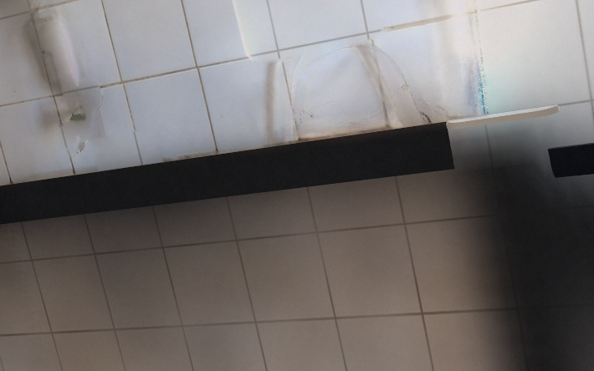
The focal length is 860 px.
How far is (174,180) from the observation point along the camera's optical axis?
1.49 metres

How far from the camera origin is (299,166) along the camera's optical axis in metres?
1.39

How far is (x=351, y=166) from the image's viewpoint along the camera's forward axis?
1.35 meters

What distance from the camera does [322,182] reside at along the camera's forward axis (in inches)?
54.40

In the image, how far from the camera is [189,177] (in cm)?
147.6

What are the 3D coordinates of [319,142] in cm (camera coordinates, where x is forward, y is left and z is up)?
(136.6, -3.5, 6.8)

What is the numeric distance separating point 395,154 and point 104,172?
0.54 m

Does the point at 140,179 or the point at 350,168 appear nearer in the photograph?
the point at 350,168

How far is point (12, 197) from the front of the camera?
1.64 meters

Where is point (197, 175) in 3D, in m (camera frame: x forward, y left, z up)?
(1.469, 0.169, 0.016)

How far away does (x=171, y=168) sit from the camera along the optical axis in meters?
1.49

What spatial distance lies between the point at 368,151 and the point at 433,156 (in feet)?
0.34

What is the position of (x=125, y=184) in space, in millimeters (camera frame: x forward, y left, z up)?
(1531, 303, 2)

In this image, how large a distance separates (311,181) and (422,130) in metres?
0.20

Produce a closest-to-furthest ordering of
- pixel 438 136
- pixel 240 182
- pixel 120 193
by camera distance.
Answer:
pixel 438 136 < pixel 240 182 < pixel 120 193

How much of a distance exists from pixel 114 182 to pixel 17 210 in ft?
0.78

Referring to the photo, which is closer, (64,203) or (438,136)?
(438,136)

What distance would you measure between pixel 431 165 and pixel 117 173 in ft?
1.87

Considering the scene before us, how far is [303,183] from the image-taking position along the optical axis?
1395 mm

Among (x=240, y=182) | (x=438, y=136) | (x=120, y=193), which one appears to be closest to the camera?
(x=438, y=136)

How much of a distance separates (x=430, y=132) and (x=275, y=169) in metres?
0.27

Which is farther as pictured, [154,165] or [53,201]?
[53,201]

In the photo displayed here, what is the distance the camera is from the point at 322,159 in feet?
4.50
